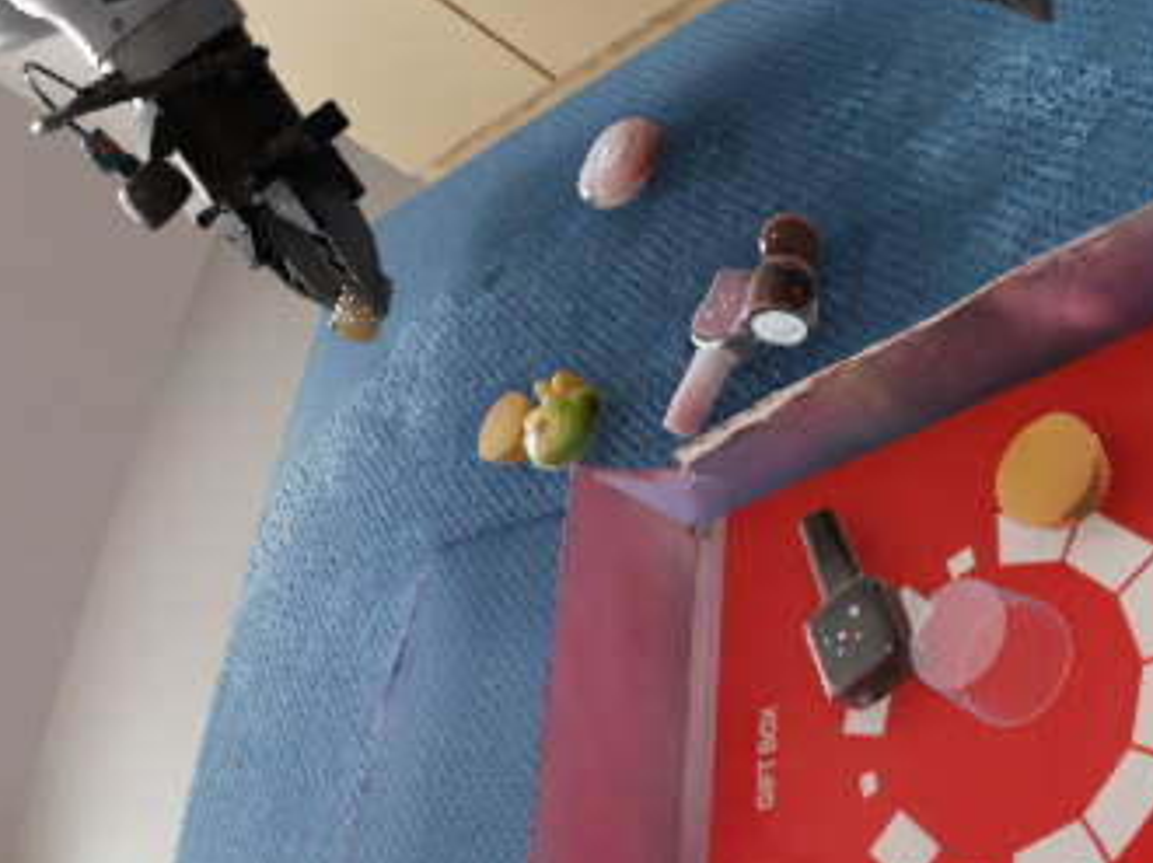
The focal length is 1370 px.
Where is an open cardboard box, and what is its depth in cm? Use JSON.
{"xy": [602, 651], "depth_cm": 51.0}
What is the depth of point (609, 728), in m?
0.495
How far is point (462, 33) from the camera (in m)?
2.597
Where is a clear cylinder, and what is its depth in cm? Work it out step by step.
Position in the image: (1011, 655)
Opposite edges: (957, 702), (1023, 596)
Span in the image = √((1023 − 957)² + (702 − 596)²) = 125 px
Physical span ≈ 3.8 cm
Distance = focal length × physical span ÷ span in the image = 1370 × 3.8 ÷ 125 = 41.6 cm
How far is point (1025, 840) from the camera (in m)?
0.386
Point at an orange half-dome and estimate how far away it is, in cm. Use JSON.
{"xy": [1053, 473], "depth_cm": 43.3}
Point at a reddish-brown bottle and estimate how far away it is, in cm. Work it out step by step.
Position in the image: (784, 281)
Opposite edges: (779, 345), (785, 213)
Span in the image = √((785 − 779)² + (345 − 213)²) = 132 px
Physical span ≈ 5.9 cm
Distance = focal length × physical span ÷ span in the image = 1370 × 5.9 ÷ 132 = 61.2 cm
